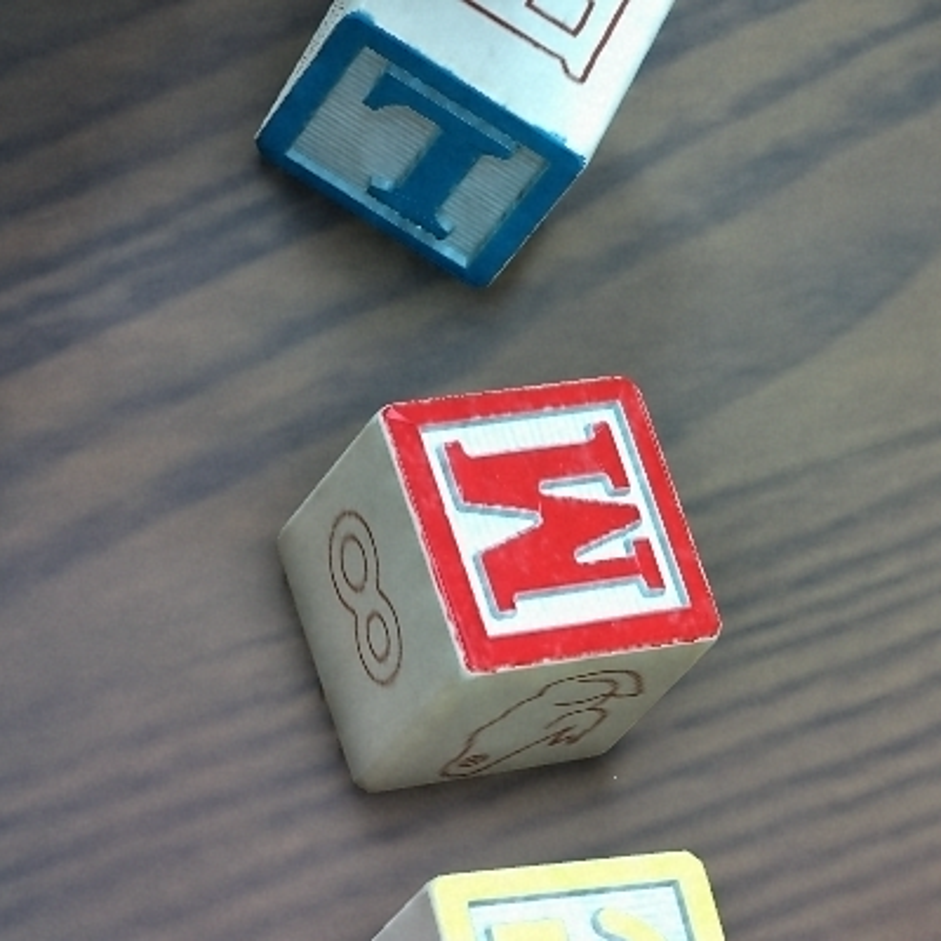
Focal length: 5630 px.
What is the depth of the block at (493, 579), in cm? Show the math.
Physical size ≈ 4.1 cm
Opposite edges: (308, 640), (684, 518)
Size in the image = √((684 - 308)² + (640 - 518)²) = 395 px
Distance = focal length · physical size / size in the image = 5630 · 4.1 / 395 = 58.4 cm
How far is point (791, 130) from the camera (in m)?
0.635
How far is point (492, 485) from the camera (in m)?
0.559
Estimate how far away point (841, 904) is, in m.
0.591
